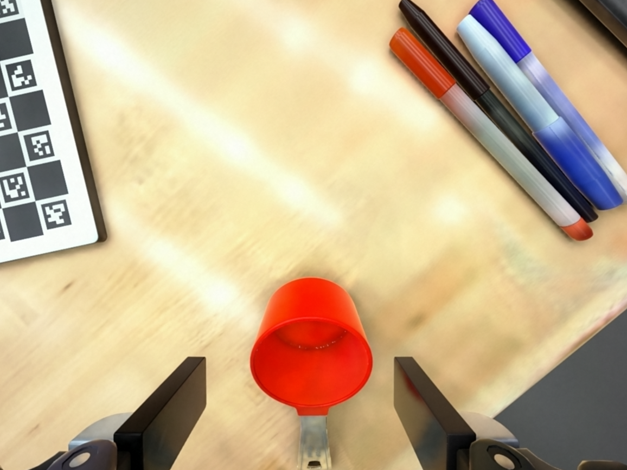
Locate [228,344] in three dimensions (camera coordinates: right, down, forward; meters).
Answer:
(-0.052, 0.067, 0.137)

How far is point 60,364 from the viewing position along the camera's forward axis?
13.6cm

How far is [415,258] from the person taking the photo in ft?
0.45

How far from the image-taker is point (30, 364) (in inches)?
5.35

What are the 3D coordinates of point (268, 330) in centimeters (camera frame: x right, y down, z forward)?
(-1.8, 3.8, 9.1)

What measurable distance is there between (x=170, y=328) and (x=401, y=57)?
208mm

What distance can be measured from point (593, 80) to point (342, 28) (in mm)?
149

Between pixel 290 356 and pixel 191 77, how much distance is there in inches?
6.75

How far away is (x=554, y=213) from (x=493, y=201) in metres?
0.03

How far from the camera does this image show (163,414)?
0.06m

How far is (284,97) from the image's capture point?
0.437 ft

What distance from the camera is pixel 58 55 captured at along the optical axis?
12.7 cm

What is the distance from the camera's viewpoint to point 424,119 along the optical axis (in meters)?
0.14

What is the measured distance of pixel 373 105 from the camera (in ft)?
0.44
